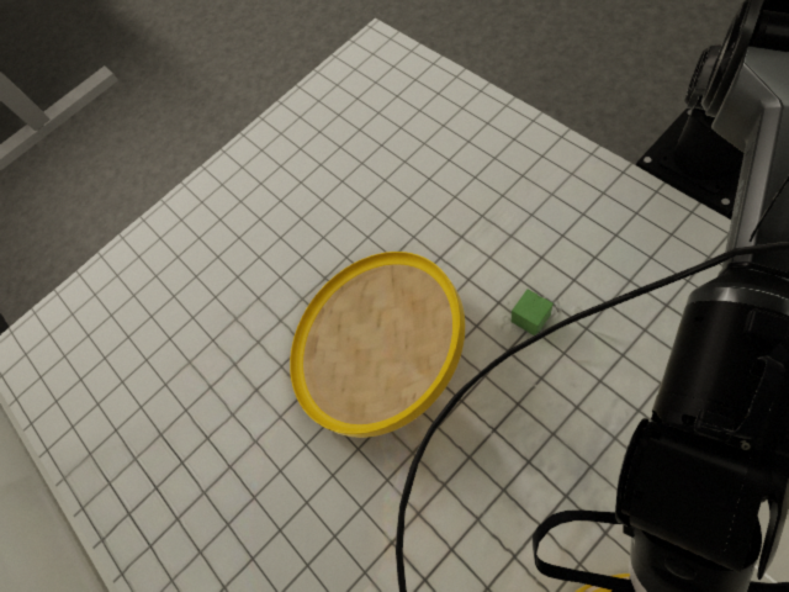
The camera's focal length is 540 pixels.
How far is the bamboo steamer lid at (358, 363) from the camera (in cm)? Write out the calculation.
Real size ≈ 21.8 cm
Edge pixels: (308, 414), (446, 276)
Size in the image = √((446 − 308)² + (414 − 276)²) = 195 px
Depth = focal length × real size ÷ size in the image = 540 × 21.8 ÷ 195 = 60.4 cm
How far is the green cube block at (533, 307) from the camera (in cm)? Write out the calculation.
Real size ≈ 4.2 cm
Edge pixels: (522, 327), (540, 297)
Size in the image = √((540 − 522)² + (327 − 297)²) = 35 px
Depth = focal length × real size ÷ size in the image = 540 × 4.2 ÷ 35 = 64.8 cm
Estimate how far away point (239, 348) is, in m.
0.683
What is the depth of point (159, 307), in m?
0.730
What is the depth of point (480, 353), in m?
0.624
